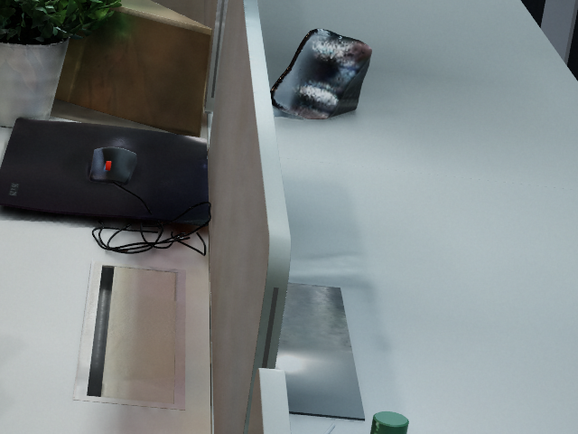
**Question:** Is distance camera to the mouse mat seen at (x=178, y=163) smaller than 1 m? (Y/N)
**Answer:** N

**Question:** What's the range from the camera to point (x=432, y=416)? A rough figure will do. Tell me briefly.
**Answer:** 2.0 m from the camera.

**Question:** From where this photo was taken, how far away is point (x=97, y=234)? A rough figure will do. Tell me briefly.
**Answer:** Around 2.4 m.

